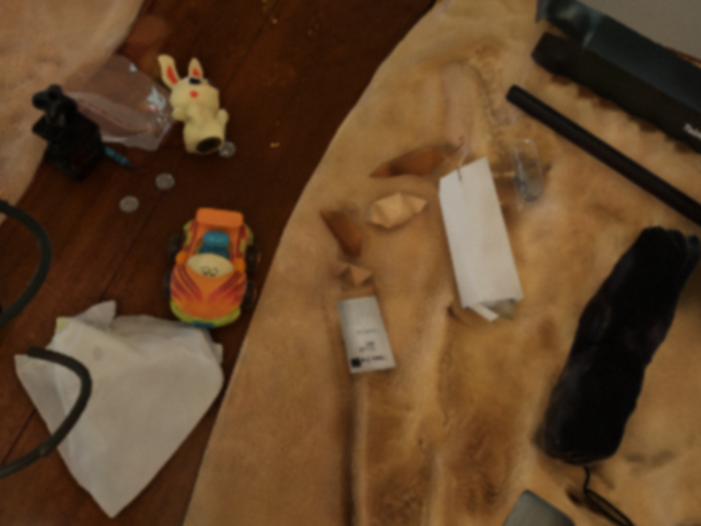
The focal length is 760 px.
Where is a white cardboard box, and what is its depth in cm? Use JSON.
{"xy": [484, 246], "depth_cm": 85.3}
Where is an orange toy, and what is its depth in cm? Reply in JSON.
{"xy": [215, 270], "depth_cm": 78.9}
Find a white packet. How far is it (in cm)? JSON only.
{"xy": [356, 313], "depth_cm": 84.0}
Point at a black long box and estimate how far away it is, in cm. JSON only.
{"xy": [688, 104], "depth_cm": 98.4}
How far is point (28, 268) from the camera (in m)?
0.823
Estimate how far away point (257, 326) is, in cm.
83.2
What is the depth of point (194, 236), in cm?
82.0
